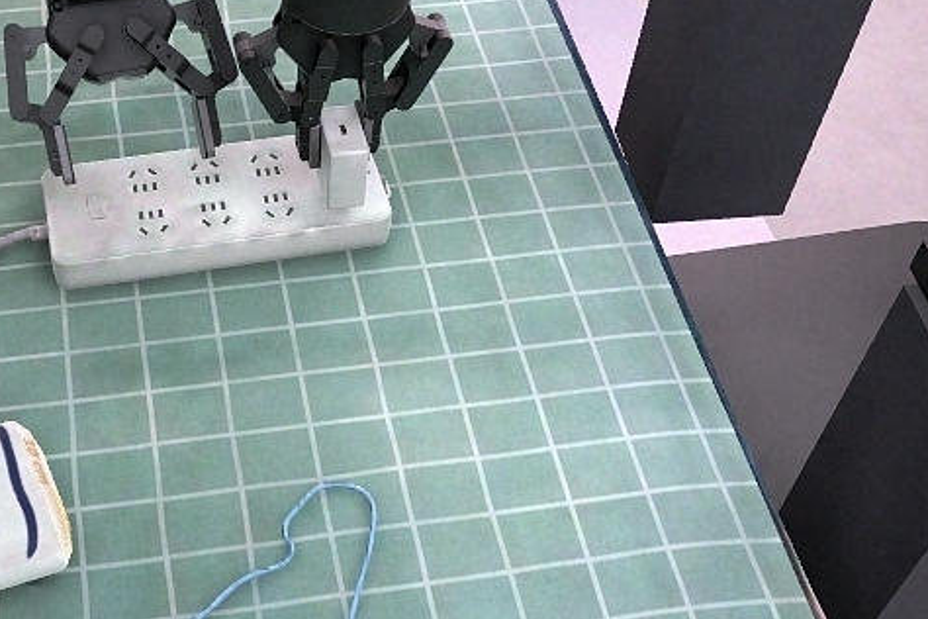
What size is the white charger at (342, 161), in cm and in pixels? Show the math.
Real size ≈ 6.6 cm
Edge pixels: (338, 209), (347, 106)
Size in the image = √((347 - 338)² + (209 - 106)²) = 103 px
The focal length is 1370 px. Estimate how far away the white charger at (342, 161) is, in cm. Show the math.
Depth = focal length × real size / size in the image = 1370 × 6.6 / 103 = 87.8 cm
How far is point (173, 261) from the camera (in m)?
0.886
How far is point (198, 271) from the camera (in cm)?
90.1
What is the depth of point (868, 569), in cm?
99.3
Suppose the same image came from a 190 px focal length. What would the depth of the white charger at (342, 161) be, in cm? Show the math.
Depth = focal length × real size / size in the image = 190 × 6.6 / 103 = 12.2 cm
